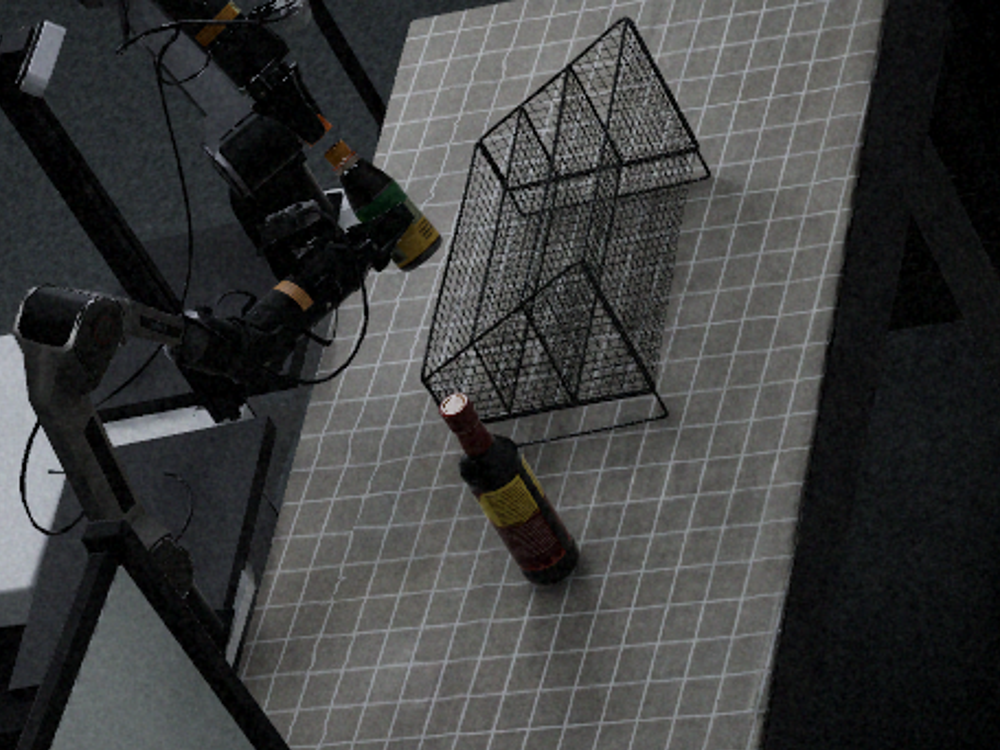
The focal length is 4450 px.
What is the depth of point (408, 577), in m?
4.539
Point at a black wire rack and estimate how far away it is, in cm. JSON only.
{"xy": [485, 152], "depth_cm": 477.6}
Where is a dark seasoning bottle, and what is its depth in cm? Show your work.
Location: (490, 461)
Opposite edges: (489, 519), (541, 487)
Span in pixels = sqrt((541 - 489)^2 + (519 - 487)^2) = 61 px
Real span: about 6.1 cm
Depth = focal length * real span / span in pixels = 4450 * 6.1 / 61 = 445.0 cm
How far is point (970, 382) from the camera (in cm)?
547.9
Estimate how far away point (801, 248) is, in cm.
461.5
